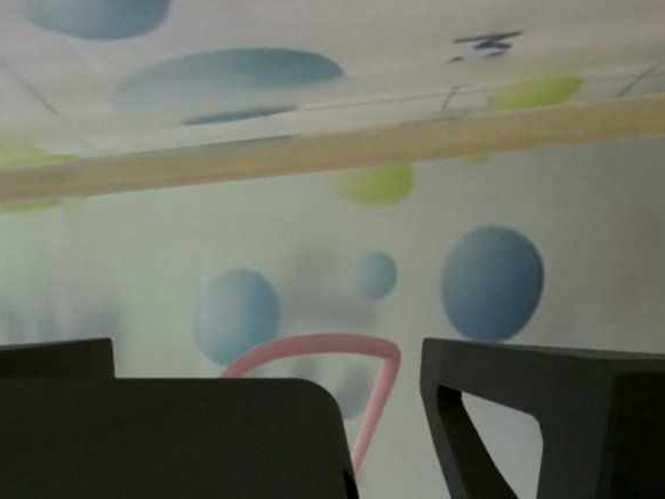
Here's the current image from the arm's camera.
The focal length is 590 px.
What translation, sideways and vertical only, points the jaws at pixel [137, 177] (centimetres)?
Centering the claw on pixel [137, 177] means moving it 6.4 cm left and 2.7 cm up.
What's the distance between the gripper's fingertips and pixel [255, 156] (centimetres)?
The Euclidean distance from the gripper fingertips to pixel [255, 156] is 14.7 cm.
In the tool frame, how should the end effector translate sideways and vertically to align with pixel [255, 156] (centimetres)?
Aligning the claw with pixel [255, 156] in the gripper's frame takes 0.7 cm left and 3.7 cm up.
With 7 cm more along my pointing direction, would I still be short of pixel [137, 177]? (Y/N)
Y
